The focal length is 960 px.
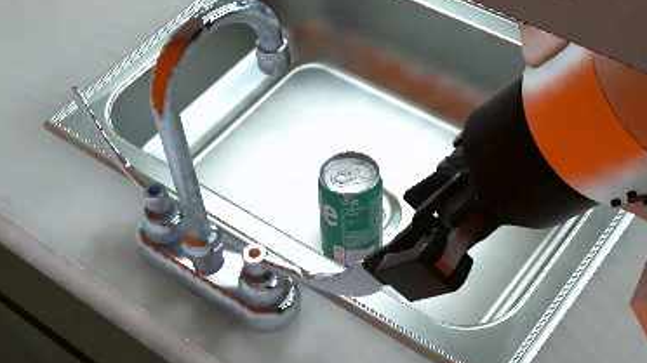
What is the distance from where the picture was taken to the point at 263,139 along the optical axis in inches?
39.38

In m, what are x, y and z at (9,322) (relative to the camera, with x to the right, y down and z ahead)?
(-0.276, 0.124, 0.843)

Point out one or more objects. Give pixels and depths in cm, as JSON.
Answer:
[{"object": "hot handle", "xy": [253, 280], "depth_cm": 70.0}, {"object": "cold handle", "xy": [166, 211], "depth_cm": 74.7}]

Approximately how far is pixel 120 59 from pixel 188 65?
0.07 metres

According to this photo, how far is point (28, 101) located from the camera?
0.91 metres

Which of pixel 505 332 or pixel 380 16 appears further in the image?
pixel 380 16

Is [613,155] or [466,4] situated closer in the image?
[613,155]

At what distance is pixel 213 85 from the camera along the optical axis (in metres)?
1.01

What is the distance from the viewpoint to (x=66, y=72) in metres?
0.93

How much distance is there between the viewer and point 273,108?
3.375 feet

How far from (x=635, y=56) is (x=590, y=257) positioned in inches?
21.89

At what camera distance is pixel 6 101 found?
0.91 metres

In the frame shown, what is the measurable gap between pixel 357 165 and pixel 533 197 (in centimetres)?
39.4

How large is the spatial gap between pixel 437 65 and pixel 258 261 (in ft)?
1.29

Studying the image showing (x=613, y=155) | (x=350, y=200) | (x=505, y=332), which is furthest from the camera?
(x=350, y=200)

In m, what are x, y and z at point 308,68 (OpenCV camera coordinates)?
(-0.016, -0.125, 1.065)

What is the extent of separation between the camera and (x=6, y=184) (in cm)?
83.9

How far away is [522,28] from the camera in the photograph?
1.453 feet
